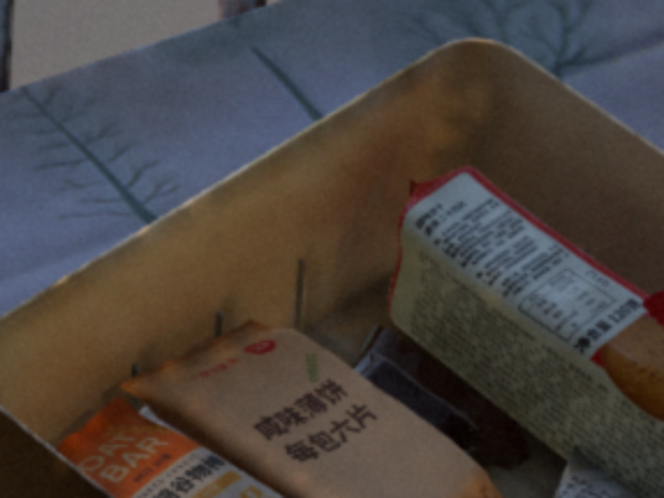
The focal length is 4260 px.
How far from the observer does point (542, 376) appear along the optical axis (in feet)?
4.599

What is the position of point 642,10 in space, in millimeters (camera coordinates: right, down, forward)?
(117, -90, 1607)

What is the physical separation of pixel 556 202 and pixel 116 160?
0.165 meters

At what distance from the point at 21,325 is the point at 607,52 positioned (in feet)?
1.100

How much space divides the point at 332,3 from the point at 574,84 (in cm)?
9.7

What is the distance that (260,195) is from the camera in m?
1.402

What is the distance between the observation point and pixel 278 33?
157.5 cm

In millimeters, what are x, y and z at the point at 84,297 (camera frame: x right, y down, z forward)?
(-79, 15, 1355)

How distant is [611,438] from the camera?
1.392 meters

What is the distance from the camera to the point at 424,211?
1420mm

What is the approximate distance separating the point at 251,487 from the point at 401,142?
0.167 metres

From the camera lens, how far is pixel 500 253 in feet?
4.625

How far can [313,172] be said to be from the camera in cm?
141.9

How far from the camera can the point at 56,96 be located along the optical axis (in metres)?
1.538
